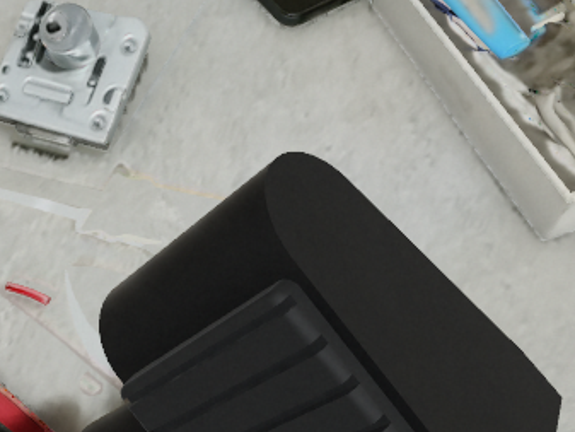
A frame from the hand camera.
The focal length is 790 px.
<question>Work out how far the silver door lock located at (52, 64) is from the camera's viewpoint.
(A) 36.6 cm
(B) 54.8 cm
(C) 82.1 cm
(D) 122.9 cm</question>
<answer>(A)</answer>
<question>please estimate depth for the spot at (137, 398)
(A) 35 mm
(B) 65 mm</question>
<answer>(B)</answer>
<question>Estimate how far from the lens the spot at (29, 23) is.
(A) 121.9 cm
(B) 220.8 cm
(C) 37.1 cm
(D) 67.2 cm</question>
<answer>(C)</answer>
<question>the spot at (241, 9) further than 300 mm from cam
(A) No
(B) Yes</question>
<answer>(B)</answer>
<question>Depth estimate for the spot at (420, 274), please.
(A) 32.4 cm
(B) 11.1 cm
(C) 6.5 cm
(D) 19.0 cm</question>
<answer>(C)</answer>
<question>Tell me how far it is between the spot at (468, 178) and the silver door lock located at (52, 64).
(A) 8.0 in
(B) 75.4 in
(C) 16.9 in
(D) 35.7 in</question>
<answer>(A)</answer>
